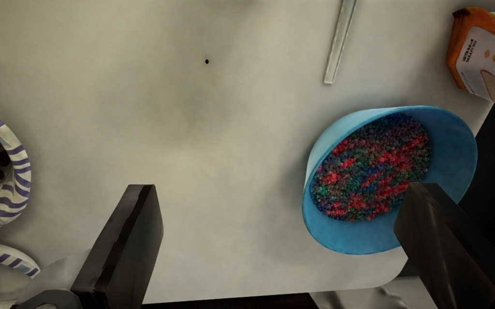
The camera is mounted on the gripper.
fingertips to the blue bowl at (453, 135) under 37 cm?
Yes.
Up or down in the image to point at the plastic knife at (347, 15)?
up
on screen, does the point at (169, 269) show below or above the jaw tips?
Below.
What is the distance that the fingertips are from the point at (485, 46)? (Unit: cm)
26.6
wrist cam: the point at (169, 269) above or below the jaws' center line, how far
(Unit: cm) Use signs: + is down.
26.3
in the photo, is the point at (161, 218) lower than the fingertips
Yes.
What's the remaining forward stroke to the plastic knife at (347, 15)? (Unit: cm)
20.7
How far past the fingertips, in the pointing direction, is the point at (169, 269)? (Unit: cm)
17.4
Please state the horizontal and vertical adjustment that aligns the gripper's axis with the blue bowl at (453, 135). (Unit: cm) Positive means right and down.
[18.6, 7.1]
